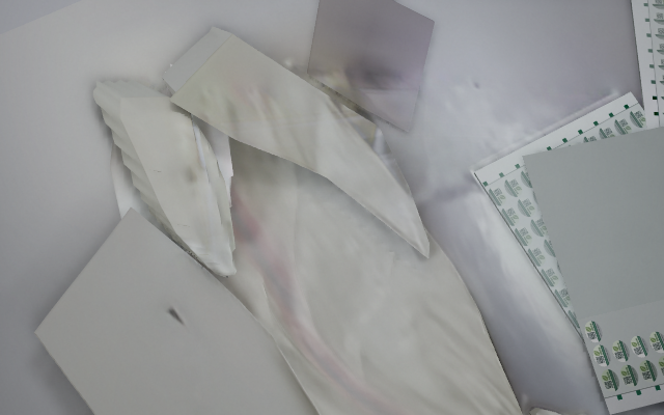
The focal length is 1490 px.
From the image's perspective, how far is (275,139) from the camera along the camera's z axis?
5.019 feet

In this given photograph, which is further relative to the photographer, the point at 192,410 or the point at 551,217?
the point at 551,217

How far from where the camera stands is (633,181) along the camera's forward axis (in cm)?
159.6

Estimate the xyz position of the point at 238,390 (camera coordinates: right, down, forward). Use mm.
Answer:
(-90, 176, 1435)

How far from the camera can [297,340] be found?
1482 mm

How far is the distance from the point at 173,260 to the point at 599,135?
1.587ft

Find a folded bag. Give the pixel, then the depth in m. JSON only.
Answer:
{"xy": [174, 184], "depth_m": 1.498}

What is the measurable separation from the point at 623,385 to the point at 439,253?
229mm

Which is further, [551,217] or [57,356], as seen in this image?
[551,217]

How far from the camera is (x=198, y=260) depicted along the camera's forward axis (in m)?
1.517

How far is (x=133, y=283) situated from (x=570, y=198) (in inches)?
18.46

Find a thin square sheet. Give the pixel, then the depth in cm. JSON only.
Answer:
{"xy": [381, 49], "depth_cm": 162.7}

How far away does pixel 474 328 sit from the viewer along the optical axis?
1.514 meters

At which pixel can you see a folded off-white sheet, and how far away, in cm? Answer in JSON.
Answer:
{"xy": [216, 61], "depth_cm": 156.4}

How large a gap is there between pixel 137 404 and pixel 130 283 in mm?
123

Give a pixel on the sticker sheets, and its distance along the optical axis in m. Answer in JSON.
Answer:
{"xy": [515, 187], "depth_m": 1.583}

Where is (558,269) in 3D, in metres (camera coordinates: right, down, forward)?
(0.236, 0.064, 1.553)

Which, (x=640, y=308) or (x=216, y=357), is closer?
(x=216, y=357)

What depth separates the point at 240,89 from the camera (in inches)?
61.09

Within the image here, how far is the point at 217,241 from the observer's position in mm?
1482

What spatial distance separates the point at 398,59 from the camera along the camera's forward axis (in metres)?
1.625
